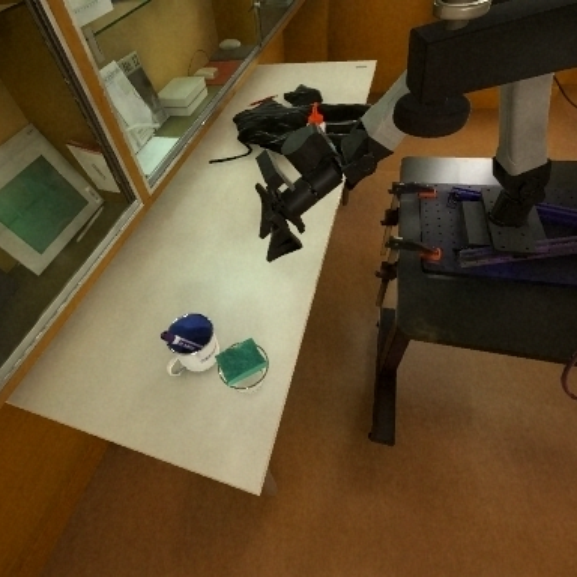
the green sponge observed depth:
62.6 centimeters
the green sponge est. width:
7.6 centimeters
